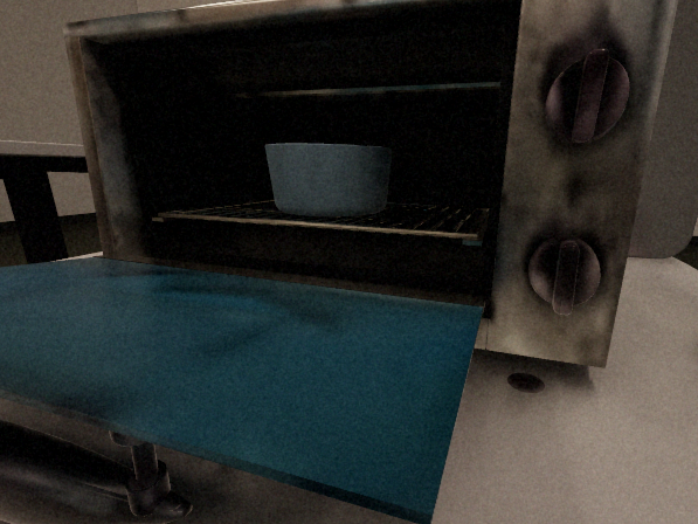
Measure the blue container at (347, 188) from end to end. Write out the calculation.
Real span ~ 9.8 cm
Opposite edges: (271, 180), (389, 180)
Span in pixels = 389 - 271 = 118 px
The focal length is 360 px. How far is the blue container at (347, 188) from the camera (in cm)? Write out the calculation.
Depth = focal length * real span / span in pixels = 360 * 9.8 / 118 = 29.9 cm
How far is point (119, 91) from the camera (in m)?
0.274
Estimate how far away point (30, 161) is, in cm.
89.2
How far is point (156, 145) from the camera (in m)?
0.299
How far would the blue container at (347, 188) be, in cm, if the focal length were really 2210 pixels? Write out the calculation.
Depth = focal length * real span / span in pixels = 2210 * 9.8 / 118 = 183.5 cm
